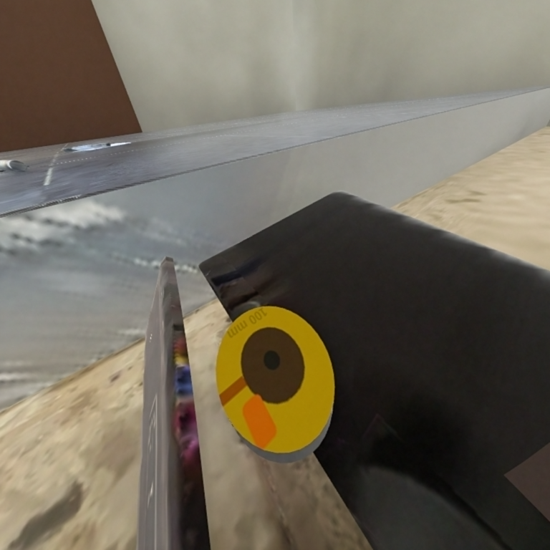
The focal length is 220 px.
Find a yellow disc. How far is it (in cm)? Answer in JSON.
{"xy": [281, 404], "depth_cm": 9.4}
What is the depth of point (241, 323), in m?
0.133
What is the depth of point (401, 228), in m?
0.216
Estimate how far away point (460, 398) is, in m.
0.107
